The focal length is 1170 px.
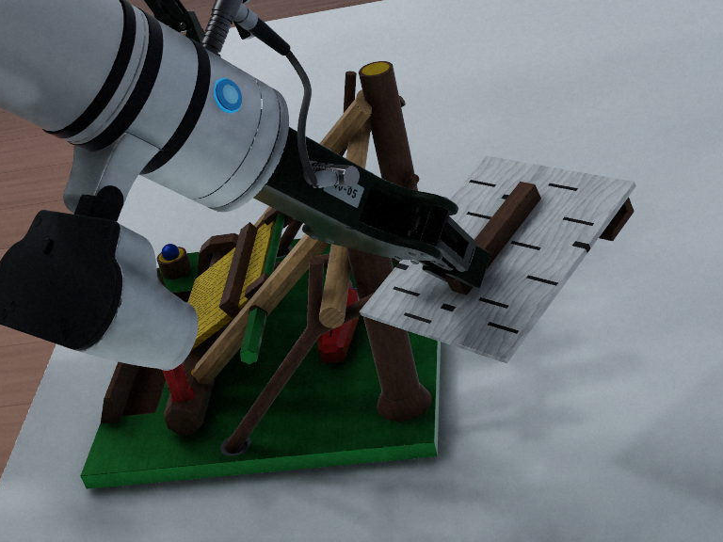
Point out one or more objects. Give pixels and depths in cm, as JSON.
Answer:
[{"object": "ridge pole", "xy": [333, 319], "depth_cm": 64.4}, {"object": "prop", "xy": [280, 375], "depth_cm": 69.2}, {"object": "red block", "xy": [174, 376], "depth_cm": 73.6}, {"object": "green rod", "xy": [249, 349], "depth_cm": 69.4}]

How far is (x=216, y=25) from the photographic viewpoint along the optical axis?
1.542ft

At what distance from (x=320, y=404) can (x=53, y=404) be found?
0.21 m

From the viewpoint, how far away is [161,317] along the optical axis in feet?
1.33

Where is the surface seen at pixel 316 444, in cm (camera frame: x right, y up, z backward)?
(-2.8, -10.7, -72.4)

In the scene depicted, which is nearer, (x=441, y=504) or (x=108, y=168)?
(x=108, y=168)

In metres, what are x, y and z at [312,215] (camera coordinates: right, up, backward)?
(-0.022, 0.024, -0.510)

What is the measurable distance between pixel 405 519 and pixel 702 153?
1.416 ft

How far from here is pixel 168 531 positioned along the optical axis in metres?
0.71

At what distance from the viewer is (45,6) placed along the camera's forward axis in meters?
0.40

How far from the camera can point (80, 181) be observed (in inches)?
17.59

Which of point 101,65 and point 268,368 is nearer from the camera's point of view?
point 101,65

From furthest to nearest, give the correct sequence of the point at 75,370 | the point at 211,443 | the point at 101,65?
1. the point at 75,370
2. the point at 211,443
3. the point at 101,65

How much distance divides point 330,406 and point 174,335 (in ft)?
1.15

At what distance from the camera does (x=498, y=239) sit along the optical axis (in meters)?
0.59

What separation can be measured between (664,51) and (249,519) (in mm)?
640

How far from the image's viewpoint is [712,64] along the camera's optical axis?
1061 mm

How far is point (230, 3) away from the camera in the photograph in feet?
1.54
